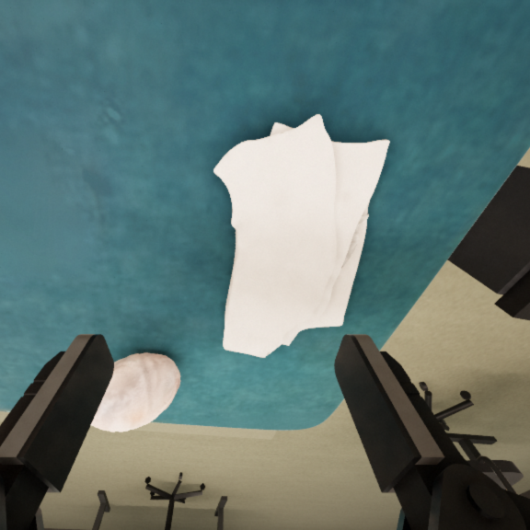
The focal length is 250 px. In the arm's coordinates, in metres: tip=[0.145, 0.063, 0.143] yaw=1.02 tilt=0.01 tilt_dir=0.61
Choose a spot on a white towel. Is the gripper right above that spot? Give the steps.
White towel: at (306, 182)
Spot straight below the gripper: (227, 200)
Offset right in the picture: about 0.068 m
Offset up in the picture: about 0.023 m
Picture right, in the arm's axes = (cos(yaw), sin(yaw)) = (cos(1.02), sin(1.02)) = (0.523, 0.852)
Picture up, in the arm's axes = (-sin(yaw), cos(yaw)) = (-0.852, 0.523)
Move = offset right * picture right + offset up * picture up = 0.068 * (0.523, 0.852) + 0.023 * (-0.852, 0.523) = (0.016, 0.070) m
New position = tip + move = (0.145, 0.063) + (0.016, 0.070) = (0.161, 0.133) m
Distance to move = sqrt(0.016^2 + 0.070^2) = 0.072 m
Lined up (within 0.02 m)? 0.072 >= 0.02, so no
